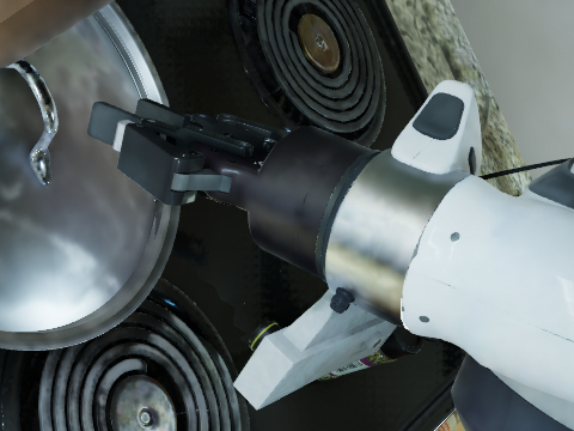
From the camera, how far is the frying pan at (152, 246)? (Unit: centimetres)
83.7 cm.

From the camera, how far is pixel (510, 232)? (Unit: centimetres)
55.9 cm.

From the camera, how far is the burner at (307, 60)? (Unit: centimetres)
113.8 cm.

